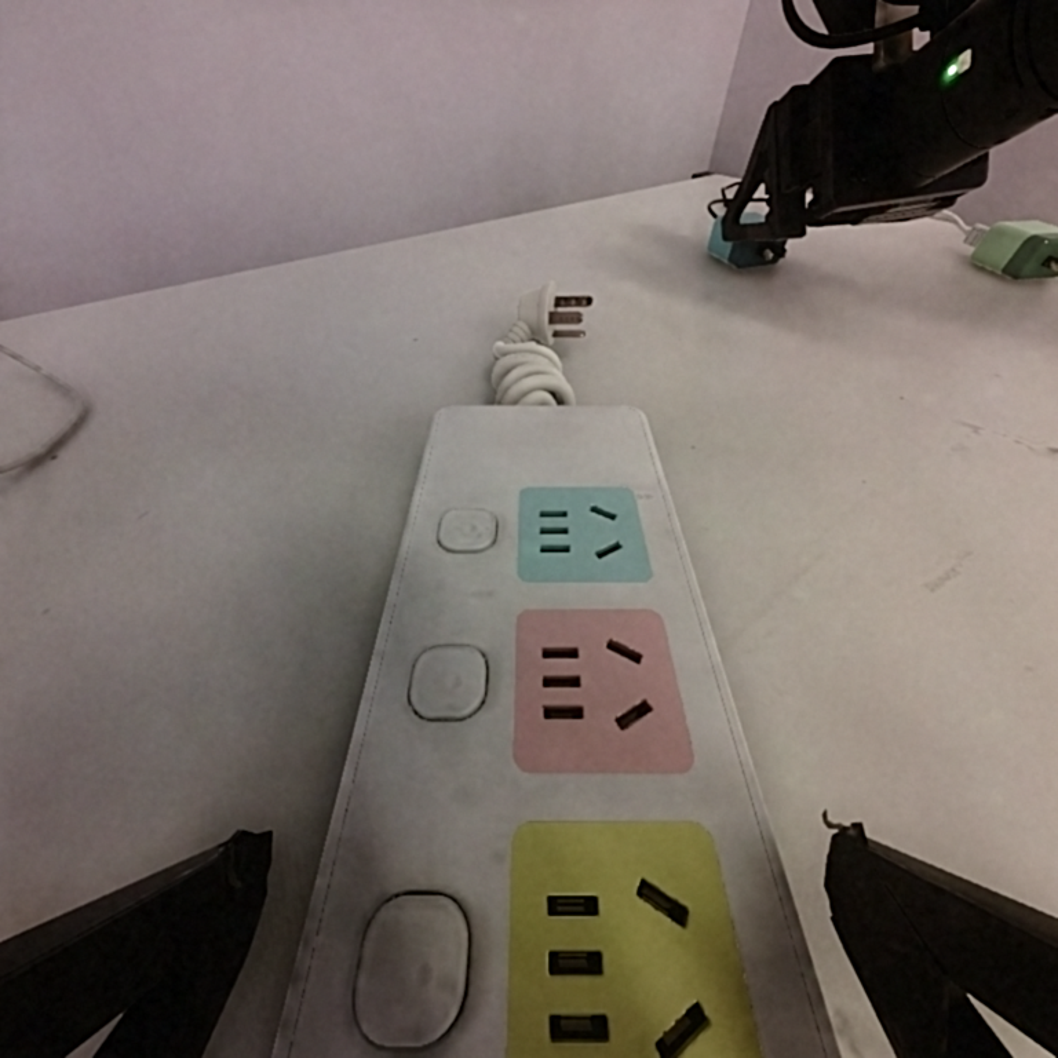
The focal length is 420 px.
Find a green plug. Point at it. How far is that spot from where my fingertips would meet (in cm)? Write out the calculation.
Where the fingertips would meet: pixel (539, 882), depth ≈ 6.8 cm
Green plug: pixel (998, 250), depth ≈ 32.0 cm
Ahead = object depth - fingertip depth = 32.0 - 6.8 = 25.2 cm
Right of the fingertips ≈ 35.5 cm
Down from the fingertips ≈ -26.9 cm
Total distance = sqrt(ahead^2 + right^2 + down^2) = sqrt(25.2^2 + 35.5^2 + (-26.9)^2) = 51.2 cm
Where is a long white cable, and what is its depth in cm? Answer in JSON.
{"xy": [50, 376], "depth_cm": 21.1}
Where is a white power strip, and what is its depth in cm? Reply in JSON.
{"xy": [568, 818], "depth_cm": 7.3}
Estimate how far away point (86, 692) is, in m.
0.118
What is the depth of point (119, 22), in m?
0.251
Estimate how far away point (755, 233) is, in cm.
27.2
